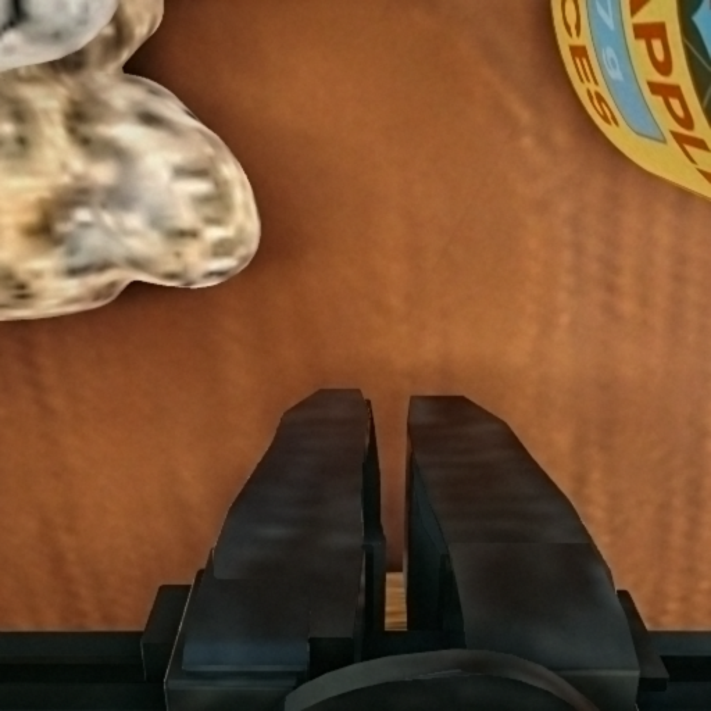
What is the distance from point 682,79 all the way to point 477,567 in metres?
0.047

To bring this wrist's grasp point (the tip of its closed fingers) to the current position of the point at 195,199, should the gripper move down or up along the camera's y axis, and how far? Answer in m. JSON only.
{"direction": "up", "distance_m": 0.033}

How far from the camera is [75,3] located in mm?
79

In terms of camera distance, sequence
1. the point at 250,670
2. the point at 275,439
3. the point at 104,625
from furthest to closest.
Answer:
the point at 104,625 > the point at 275,439 > the point at 250,670

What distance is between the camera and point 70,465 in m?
0.135

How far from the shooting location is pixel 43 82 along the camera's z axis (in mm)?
93

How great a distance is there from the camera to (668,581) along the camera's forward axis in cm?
14.4

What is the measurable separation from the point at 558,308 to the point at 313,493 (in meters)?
0.059

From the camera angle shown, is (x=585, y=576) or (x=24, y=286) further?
(x=24, y=286)

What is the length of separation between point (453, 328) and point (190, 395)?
0.044 m

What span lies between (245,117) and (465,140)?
0.032m

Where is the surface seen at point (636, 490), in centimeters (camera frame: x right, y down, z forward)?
(4.8, 2.3, 13.8)

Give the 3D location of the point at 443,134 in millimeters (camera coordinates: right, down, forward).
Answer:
(13, -32, 116)

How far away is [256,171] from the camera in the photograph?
0.118 meters

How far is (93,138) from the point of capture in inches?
3.70

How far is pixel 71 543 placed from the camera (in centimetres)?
14.1

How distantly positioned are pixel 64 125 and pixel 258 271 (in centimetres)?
3.8

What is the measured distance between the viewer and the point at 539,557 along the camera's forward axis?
74 mm

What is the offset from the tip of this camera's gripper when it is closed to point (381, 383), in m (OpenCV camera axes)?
(0.000, -0.012, 0.015)

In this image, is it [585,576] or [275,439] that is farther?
[275,439]

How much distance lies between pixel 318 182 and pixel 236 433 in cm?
4.3

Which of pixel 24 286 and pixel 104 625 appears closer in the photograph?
pixel 24 286

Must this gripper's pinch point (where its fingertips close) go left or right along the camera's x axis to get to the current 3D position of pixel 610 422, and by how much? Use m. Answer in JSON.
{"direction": "right", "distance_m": 0.037}

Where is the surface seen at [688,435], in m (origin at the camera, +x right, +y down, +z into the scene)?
(0.055, 0.013, 0.134)

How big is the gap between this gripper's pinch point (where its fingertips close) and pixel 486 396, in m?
0.025

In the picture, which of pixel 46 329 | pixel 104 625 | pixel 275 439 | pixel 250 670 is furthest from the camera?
pixel 104 625

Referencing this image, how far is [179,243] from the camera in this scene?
90mm
